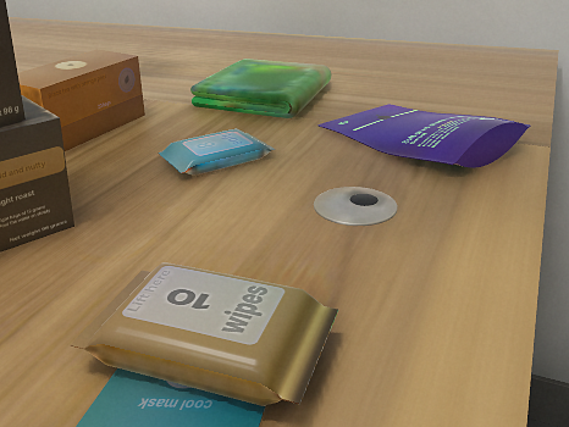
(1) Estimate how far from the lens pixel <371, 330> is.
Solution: 14.9 inches
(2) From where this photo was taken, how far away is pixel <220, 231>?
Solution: 19.2 inches
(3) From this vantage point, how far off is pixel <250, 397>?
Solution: 12.2 inches
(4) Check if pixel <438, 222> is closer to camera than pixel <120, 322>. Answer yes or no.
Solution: no
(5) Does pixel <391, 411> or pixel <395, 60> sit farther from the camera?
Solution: pixel <395, 60>
